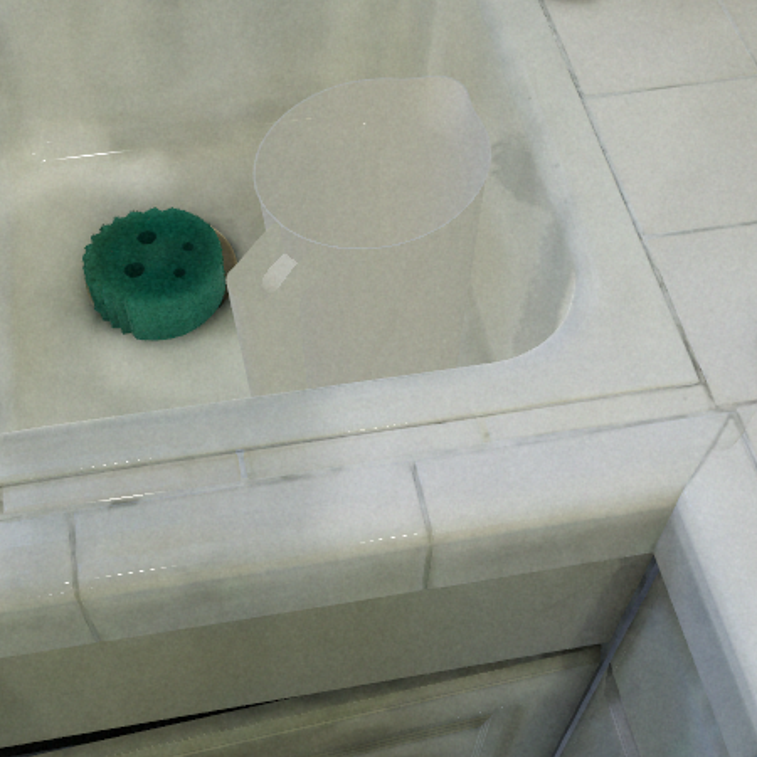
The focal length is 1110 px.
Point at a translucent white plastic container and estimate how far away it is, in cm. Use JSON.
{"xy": [372, 187], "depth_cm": 70.1}
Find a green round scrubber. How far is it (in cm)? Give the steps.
Position in the image: (150, 280)
Opposite edges: (87, 285), (223, 263)
Apparent span = √((223 - 87)² + (285 - 263)²) = 138 px
True span ≈ 9.8 cm
Distance from the camera = focal length · true span / apparent span = 1110 · 9.8 / 138 = 78.8 cm
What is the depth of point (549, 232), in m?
0.620
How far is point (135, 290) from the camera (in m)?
0.776
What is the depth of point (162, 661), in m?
0.585
